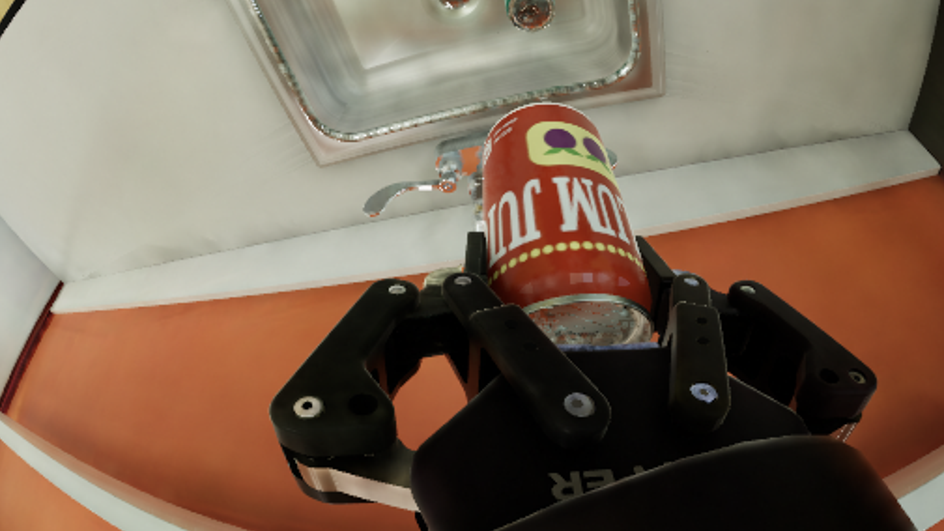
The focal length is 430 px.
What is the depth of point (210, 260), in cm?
73.0
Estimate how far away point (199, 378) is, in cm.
55.0
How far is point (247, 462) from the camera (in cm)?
43.3
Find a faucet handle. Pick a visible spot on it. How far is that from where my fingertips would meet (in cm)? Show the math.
Where the fingertips would meet: at (554, 251), depth: about 16.9 cm
Faucet handle: at (382, 199), depth: about 51.5 cm
Forward = object depth - fingertip depth = 51.5 - 16.9 = 34.6 cm
Right of the fingertips: about -14.0 cm
Down from the fingertips: about -3.9 cm
Total distance = sqrt(forward^2 + right^2 + down^2) = sqrt(34.6^2 + (-14.0)^2 + (-3.9)^2) = 37.5 cm
